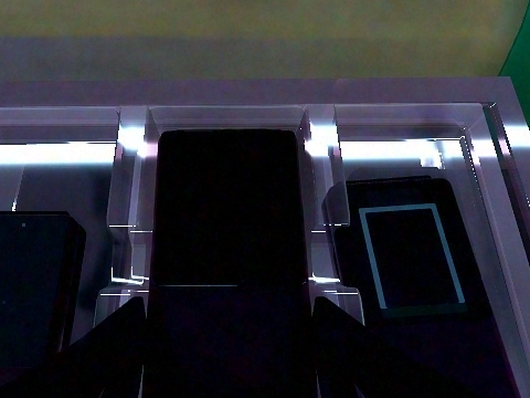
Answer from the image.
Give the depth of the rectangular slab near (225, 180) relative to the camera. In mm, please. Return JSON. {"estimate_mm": 131}
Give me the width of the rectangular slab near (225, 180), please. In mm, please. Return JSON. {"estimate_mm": 50}
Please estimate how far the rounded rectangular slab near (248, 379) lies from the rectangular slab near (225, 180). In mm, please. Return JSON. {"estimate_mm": 66}
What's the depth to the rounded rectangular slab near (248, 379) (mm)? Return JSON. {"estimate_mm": 111}
